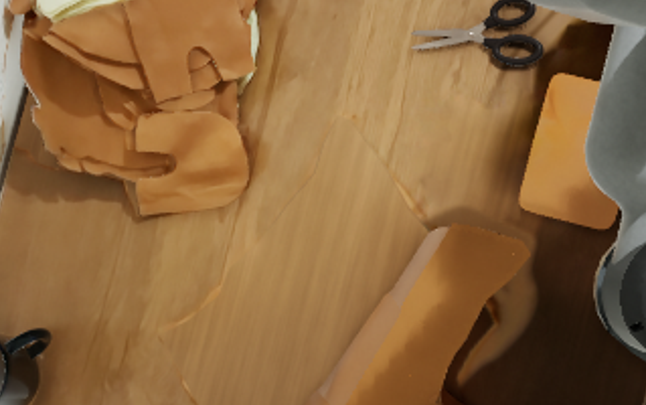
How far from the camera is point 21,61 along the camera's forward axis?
4681 millimetres

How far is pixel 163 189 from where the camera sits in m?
4.689

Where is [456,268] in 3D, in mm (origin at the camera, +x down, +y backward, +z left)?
(60, -4517, -121)

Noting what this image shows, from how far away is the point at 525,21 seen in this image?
4621 millimetres

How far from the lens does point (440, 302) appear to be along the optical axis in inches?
177.84

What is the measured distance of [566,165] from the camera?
4603 mm

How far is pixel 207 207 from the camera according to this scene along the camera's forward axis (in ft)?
15.377

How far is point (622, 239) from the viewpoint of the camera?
397.9 cm

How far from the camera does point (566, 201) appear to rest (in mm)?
4600

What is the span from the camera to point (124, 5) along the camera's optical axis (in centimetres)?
465.3
